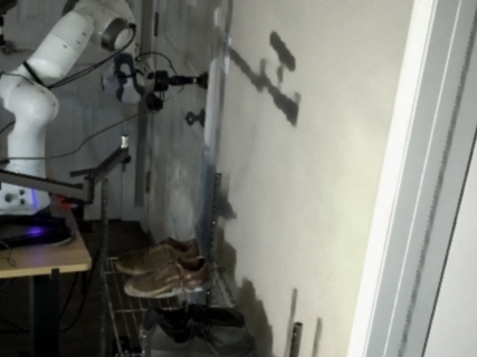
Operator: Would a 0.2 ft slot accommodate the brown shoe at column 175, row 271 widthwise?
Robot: No
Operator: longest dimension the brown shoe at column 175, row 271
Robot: 0.9 ft
